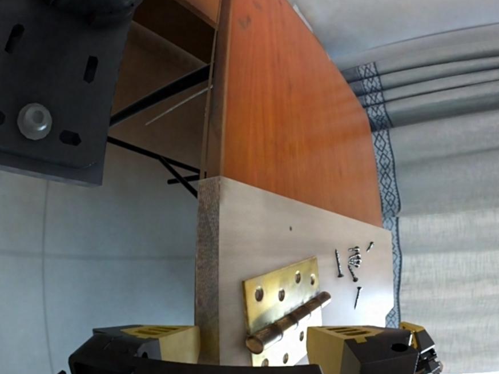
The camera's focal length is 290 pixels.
How close are the fingertips to the brass door hinge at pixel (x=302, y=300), distance-wise?
Answer: 8 cm.
left/right distance from the fingertips to point (x=298, y=109)
Answer: Right 5 cm.
how far till the fingertips are even with point (x=292, y=176)
Answer: 16 cm.
If the end effector should aim straight at point (x=250, y=55), what in-plane move is needed?
Answer: Left 0 cm, up 22 cm.
Point (x=292, y=176) — how much sideways and how much up or down to line up?
Answer: Right 4 cm, up 9 cm.
Point (x=298, y=109): how far in front of the fingers, along the direction the hand points?
Answer: 20 cm.
Gripper-frame vertical error to point (x=298, y=109)?
Answer: Up 18 cm.
